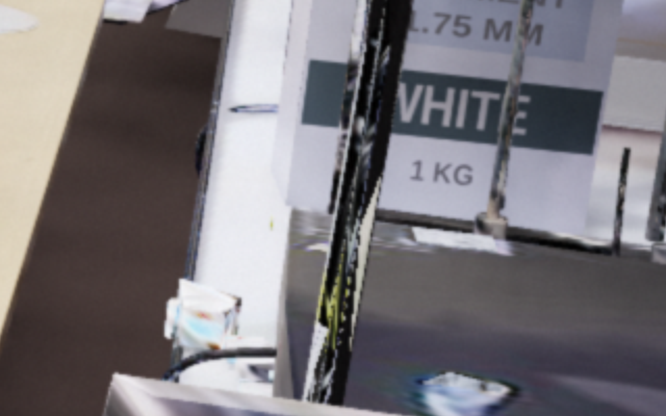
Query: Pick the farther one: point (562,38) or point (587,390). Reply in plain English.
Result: Point (562,38) is the farther one.
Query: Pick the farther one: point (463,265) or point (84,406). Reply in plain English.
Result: Point (84,406) is the farther one.
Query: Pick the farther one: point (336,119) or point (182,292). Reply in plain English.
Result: Point (336,119) is the farther one.
